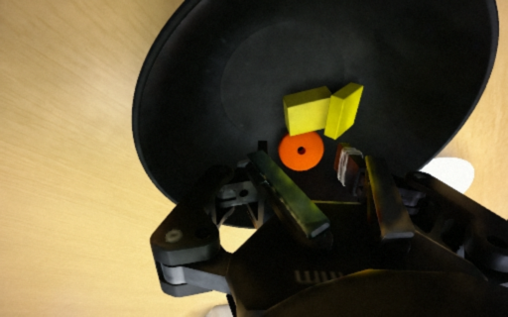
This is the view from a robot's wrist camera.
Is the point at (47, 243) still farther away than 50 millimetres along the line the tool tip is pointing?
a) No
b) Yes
a
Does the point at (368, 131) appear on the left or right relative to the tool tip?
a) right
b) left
a
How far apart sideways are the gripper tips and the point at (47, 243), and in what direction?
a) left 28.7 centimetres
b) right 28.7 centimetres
a
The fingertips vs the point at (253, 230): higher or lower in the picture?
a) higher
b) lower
a
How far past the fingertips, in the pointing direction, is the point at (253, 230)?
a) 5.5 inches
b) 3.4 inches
b
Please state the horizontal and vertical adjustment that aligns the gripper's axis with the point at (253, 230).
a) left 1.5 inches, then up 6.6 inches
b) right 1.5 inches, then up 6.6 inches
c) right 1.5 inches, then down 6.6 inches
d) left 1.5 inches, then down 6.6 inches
d
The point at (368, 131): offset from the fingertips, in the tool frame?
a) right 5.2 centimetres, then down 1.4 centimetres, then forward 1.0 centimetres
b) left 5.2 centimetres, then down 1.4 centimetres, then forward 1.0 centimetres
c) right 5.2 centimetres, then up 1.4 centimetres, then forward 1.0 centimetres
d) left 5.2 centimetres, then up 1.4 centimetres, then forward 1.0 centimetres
c
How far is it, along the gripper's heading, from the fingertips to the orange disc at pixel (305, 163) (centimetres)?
0.9 centimetres
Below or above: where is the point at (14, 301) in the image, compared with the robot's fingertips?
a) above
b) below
b
